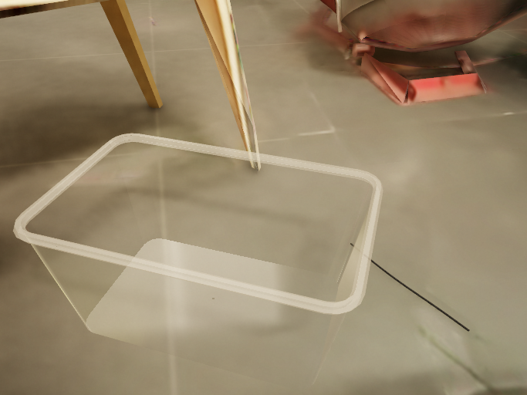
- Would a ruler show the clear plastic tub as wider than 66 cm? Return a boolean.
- False
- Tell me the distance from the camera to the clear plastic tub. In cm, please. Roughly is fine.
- About 39 cm.
